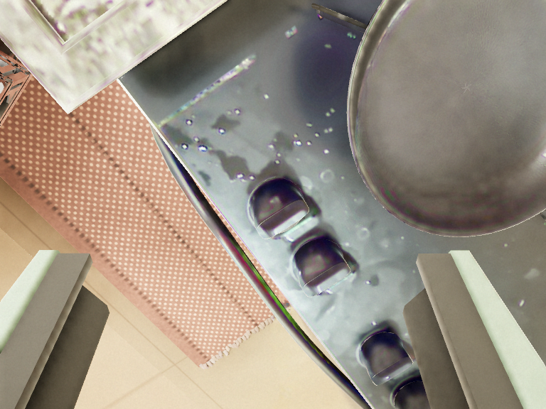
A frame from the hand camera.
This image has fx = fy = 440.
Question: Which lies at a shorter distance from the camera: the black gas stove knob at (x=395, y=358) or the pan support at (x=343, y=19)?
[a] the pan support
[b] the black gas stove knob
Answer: a

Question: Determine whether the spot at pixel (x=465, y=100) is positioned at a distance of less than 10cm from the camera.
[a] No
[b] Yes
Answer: a

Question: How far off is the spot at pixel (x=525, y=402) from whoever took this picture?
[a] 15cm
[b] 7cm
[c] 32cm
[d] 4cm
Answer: b

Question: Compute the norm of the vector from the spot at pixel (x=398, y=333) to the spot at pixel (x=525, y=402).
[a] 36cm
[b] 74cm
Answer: a

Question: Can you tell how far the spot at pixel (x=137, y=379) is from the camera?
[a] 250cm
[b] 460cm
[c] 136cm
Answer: c

